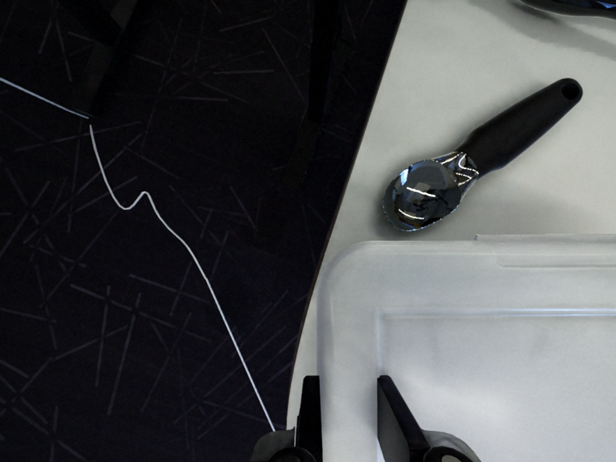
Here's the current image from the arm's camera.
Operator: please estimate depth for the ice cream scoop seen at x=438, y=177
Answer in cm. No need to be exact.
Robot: 17
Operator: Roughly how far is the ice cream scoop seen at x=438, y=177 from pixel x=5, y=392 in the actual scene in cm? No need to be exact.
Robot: 149
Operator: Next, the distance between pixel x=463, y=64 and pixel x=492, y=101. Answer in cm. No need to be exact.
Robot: 4
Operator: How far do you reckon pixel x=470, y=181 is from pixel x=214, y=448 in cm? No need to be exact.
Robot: 118
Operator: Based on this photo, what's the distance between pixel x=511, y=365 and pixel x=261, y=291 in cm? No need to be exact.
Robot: 88
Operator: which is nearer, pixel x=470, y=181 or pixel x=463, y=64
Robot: pixel x=470, y=181
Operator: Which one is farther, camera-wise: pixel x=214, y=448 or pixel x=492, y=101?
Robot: pixel x=214, y=448
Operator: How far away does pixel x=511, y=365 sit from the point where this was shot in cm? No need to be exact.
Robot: 9
